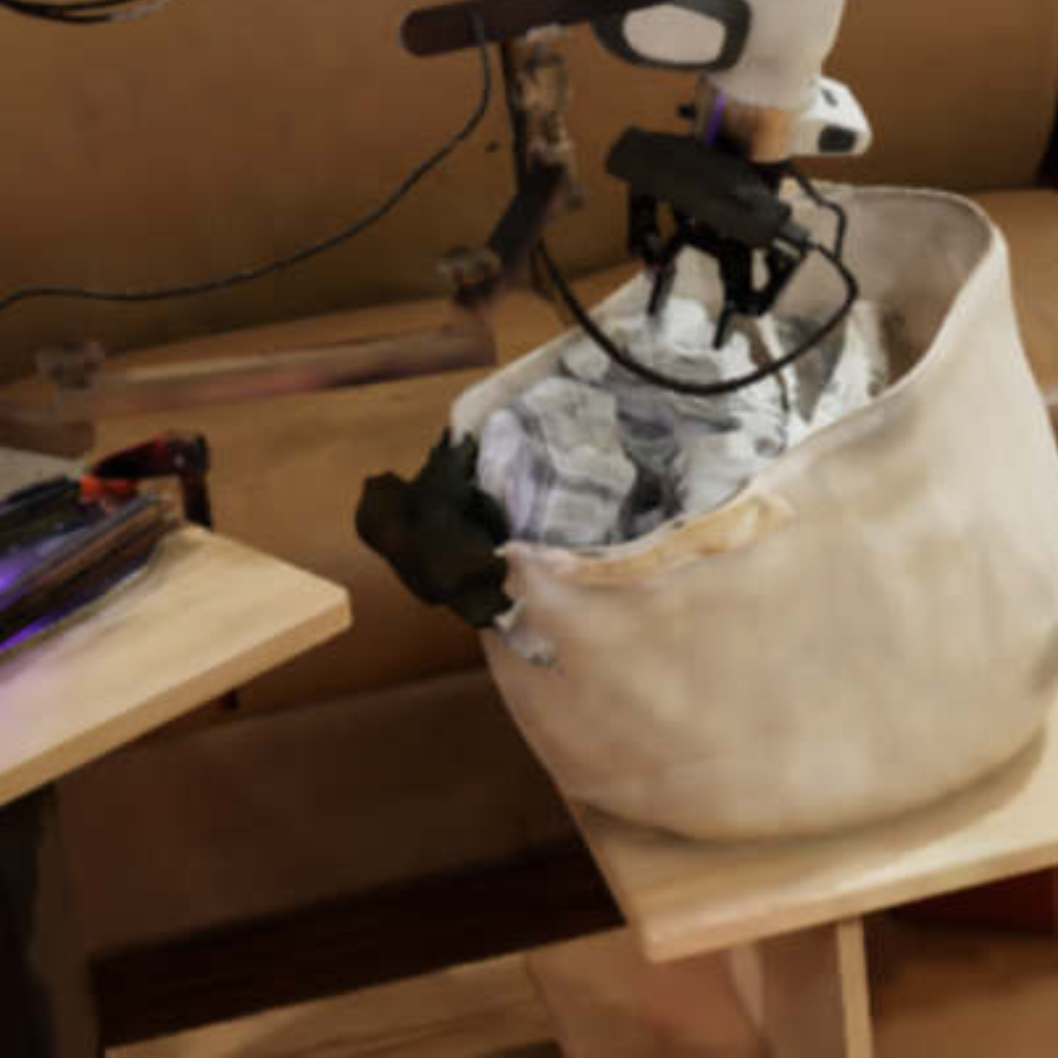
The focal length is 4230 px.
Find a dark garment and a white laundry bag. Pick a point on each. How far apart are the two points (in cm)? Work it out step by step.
Dark garment: pixel (414, 540), depth ≈ 301.7 cm
White laundry bag: pixel (890, 580), depth ≈ 306.6 cm
Difference in the image plane ≈ 33.9 cm
Depth difference = 306.6 - 301.7 = 4.9 cm
Total distance = sqrt(difference in the image plane^2 + depth difference^2) = sqrt(33.9^2 + 4.9^2) = 34.3 cm
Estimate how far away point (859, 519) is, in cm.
303.9
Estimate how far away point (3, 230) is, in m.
3.965
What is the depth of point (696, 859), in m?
3.156
